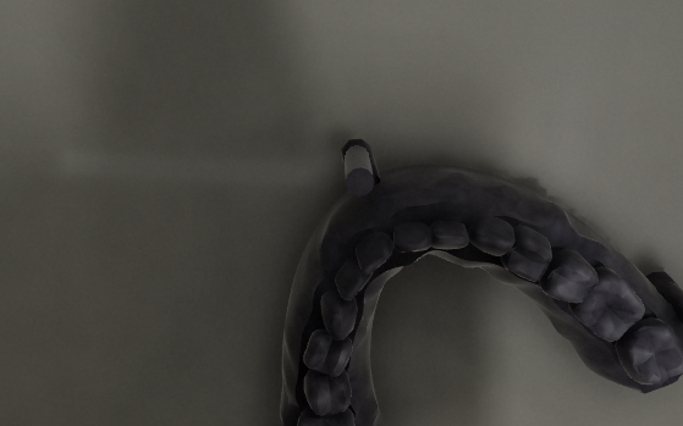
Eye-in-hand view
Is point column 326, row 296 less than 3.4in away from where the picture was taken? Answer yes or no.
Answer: no
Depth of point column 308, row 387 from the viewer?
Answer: 5.6in
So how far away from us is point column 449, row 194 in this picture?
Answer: 5.5in
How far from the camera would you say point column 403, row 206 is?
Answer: 5.5in
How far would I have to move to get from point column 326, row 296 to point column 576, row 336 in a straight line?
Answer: 1.8in
